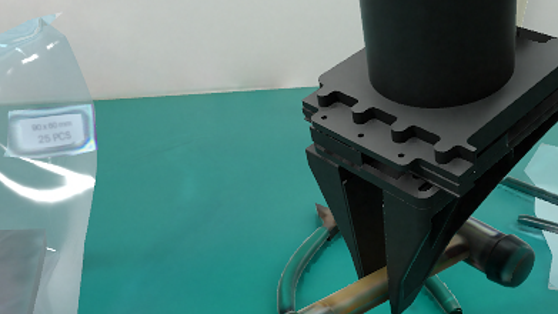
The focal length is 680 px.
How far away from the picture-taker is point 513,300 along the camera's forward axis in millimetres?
453

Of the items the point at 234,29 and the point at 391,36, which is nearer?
the point at 391,36

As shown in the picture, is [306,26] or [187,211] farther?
[306,26]

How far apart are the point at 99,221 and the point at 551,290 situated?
329mm

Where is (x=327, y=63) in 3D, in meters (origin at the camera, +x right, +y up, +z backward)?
(0.062, 0.119, -0.863)

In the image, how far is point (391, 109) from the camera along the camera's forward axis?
0.826ft

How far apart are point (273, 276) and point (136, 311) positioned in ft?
0.313

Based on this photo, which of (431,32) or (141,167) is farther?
(141,167)

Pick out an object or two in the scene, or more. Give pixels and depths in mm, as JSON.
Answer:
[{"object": "green handled side cutters", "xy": [303, 250], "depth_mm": 466}]

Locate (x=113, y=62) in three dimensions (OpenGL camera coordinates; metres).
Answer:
(-0.177, 0.102, -0.738)

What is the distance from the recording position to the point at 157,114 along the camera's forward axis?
2.366ft

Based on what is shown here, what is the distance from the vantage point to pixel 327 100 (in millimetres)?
269

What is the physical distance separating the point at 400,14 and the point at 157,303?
26.2 centimetres

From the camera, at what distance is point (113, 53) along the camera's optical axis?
2.411 ft

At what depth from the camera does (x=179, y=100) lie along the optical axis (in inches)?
30.28

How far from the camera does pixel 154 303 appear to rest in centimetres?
41.9

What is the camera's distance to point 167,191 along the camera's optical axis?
1.834 ft

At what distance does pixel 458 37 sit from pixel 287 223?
0.317 m
